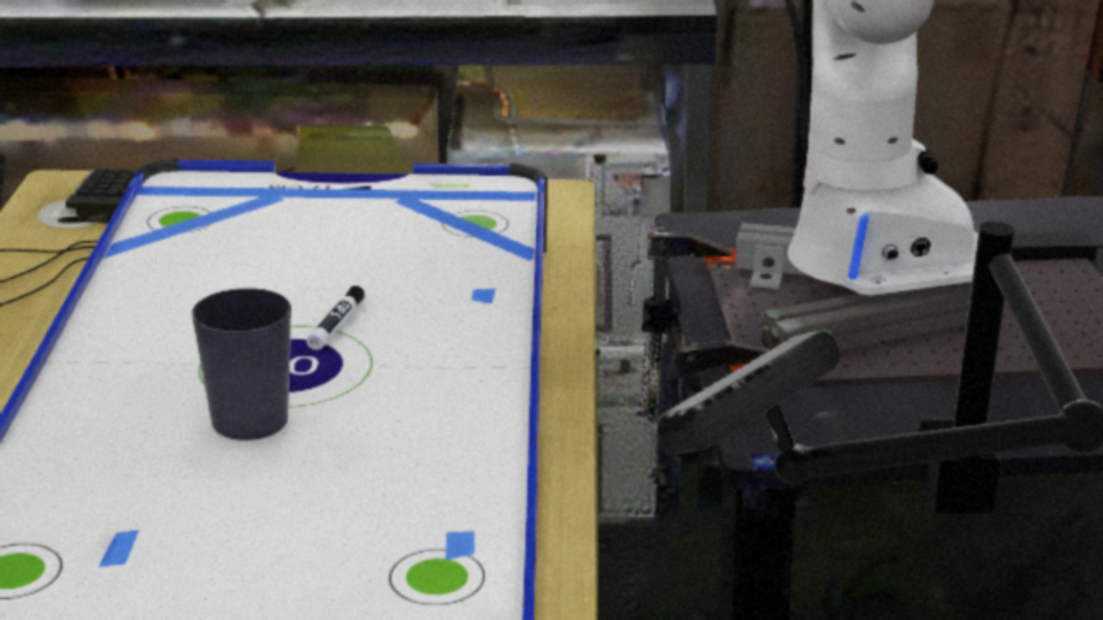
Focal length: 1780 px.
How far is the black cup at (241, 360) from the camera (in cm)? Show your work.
Real span ≈ 14.0 cm
Endpoints: (241, 288), (241, 440)
Apparent span = 440 - 288 = 152 px
Depth = focal length * real span / apparent span = 1780 * 14.0 / 152 = 163.9 cm
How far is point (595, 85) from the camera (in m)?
2.74
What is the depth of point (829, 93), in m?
1.87
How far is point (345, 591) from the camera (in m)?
1.42
